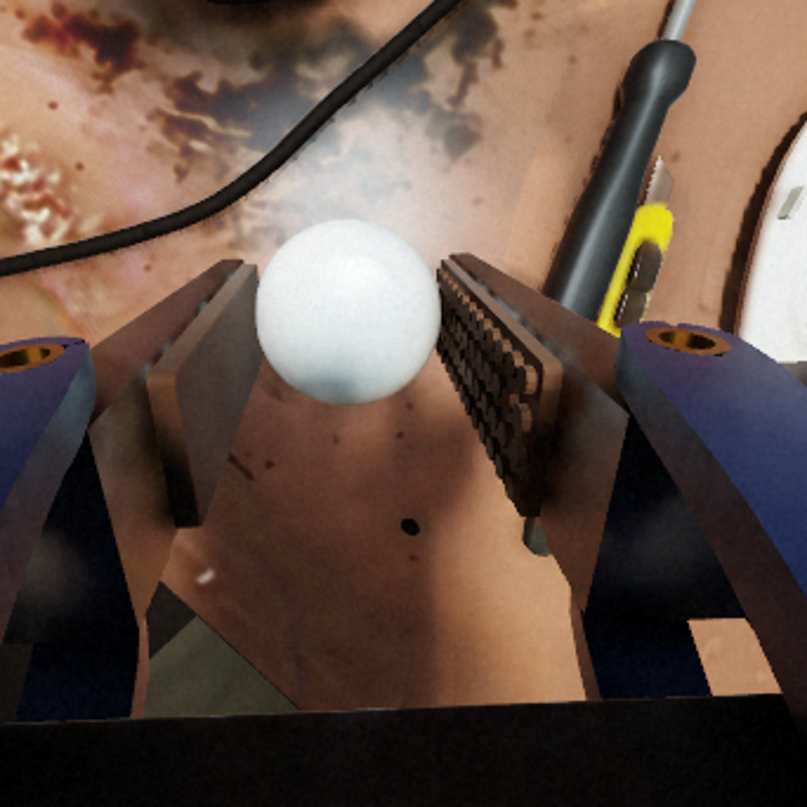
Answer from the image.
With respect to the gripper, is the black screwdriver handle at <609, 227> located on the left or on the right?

It's right for the black screwdriver handle at <609, 227>.

